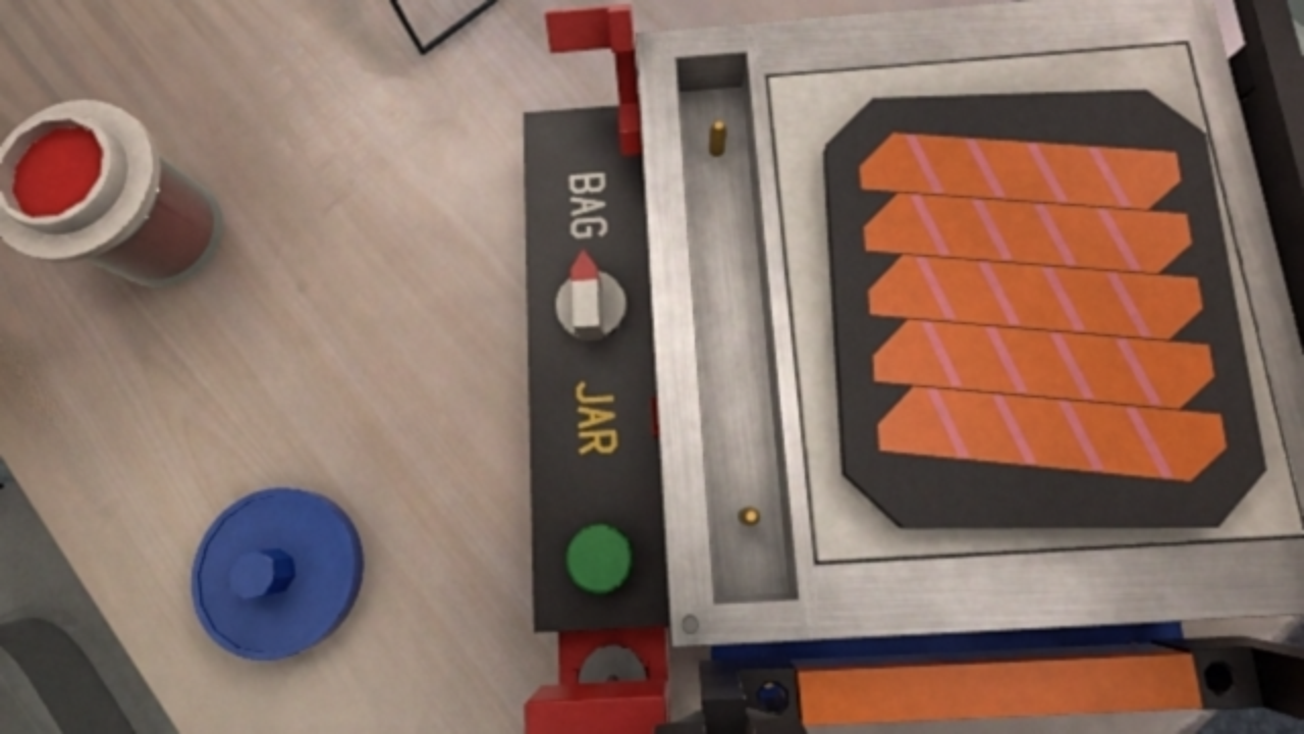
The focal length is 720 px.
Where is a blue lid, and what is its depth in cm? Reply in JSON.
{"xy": [296, 590], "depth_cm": 30.2}
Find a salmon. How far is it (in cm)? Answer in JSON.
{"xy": [1070, 249], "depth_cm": 23.5}
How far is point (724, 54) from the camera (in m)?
0.265
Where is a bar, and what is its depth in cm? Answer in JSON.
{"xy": [979, 684], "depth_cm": 22.7}
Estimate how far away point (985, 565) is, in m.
0.223
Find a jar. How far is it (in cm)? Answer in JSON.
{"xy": [155, 231], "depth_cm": 31.0}
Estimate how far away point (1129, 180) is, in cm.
23.9
